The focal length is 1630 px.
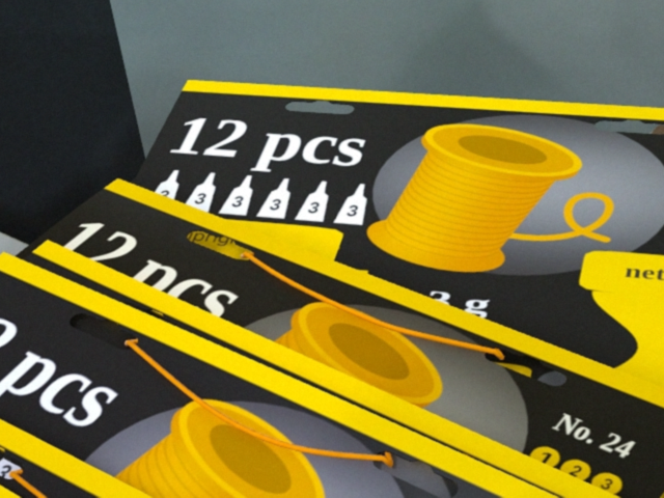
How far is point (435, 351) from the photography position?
1.611 ft

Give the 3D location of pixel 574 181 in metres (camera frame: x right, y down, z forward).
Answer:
(0.084, -0.024, 0.566)

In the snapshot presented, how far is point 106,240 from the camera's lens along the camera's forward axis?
21.58 inches

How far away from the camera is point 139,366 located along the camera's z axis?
1.615ft

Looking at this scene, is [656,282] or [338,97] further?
[338,97]

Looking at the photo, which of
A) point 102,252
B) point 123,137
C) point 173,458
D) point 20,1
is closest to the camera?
point 173,458

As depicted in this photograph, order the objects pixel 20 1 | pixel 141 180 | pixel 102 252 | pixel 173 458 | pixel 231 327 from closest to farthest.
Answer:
pixel 173 458 < pixel 231 327 < pixel 102 252 < pixel 141 180 < pixel 20 1

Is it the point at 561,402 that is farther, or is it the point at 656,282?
the point at 656,282

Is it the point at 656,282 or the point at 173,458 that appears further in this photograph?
the point at 656,282

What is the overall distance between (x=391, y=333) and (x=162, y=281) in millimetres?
80

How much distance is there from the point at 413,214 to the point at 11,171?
0.45m

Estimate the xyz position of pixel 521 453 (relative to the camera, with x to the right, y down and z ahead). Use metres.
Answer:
(0.052, 0.057, 0.451)

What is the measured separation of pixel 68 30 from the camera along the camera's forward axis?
96.2cm

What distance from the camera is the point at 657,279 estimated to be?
524mm

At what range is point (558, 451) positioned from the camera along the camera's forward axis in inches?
17.89

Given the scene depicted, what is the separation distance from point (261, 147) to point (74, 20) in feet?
1.30

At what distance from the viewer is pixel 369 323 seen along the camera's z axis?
0.50 meters

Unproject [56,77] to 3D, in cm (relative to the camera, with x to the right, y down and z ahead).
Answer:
(-16.3, -10.2, 96.5)

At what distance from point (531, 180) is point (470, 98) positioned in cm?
5.5

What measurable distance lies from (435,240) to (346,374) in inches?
3.20

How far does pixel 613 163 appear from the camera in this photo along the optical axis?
0.57m

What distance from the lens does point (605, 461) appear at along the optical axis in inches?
17.73

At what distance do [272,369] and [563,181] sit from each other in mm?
142
